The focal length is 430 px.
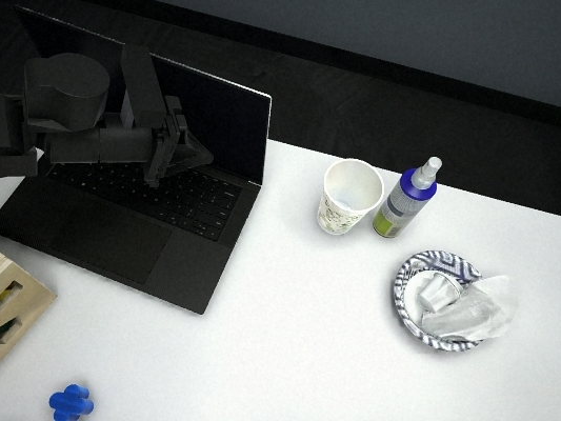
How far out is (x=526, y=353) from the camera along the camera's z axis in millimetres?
643

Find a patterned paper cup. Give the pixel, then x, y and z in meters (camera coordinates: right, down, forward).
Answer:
(348, 183), at (0.108, -0.042, 0.677)

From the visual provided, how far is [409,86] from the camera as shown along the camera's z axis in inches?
71.90

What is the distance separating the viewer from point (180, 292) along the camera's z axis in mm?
616

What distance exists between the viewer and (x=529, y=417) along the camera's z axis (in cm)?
60.2

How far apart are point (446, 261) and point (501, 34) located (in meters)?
1.24

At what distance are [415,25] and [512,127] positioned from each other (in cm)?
61.1

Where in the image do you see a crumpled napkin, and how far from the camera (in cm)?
(489, 300), 62.5 cm

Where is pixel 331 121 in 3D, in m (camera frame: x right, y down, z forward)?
(0.199, -0.351, 1.699)

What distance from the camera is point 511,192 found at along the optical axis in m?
1.63

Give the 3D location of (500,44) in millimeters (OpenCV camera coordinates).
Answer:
(803, -605, 1563)

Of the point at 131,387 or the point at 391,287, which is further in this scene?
the point at 391,287

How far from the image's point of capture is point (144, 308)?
61.5 cm

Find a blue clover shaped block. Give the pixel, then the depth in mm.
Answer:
(76, 396), 520 mm

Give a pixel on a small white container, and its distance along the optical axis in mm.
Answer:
(441,294), 625 mm

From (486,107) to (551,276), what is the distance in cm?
131.4

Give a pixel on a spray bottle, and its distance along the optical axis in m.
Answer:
(411, 196), 0.587 m

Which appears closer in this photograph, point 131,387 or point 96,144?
point 96,144

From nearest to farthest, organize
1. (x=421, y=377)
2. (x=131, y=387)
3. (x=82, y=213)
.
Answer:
(x=131, y=387)
(x=421, y=377)
(x=82, y=213)

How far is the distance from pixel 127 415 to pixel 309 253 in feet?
1.10

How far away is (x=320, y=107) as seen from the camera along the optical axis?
5.660 ft

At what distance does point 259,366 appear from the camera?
1.954ft
